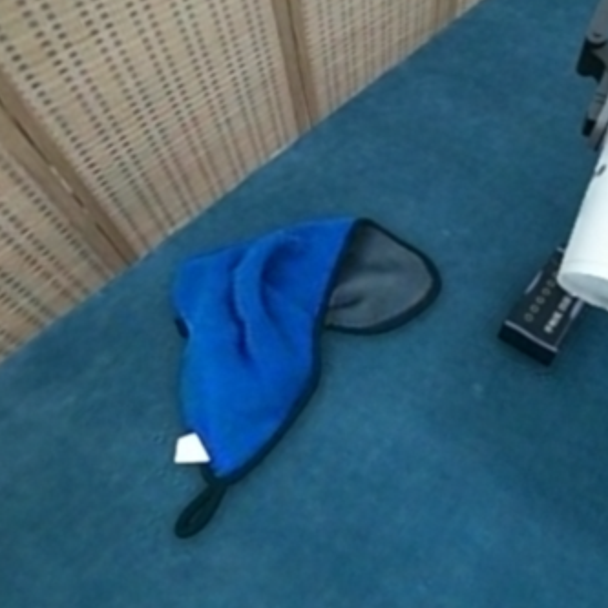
Euclidean the point at (241, 367)–the point at (223, 307) (mm)	64
farther from lens, the point at (212, 402) or the point at (360, 221)	point at (360, 221)
farther of the point at (366, 236) and the point at (238, 429)	point at (366, 236)
distance from the point at (289, 397) to the point at (238, 429) (mm)	46
estimated 3D distance, the point at (366, 236) to the point at (212, 402) (mm)	215
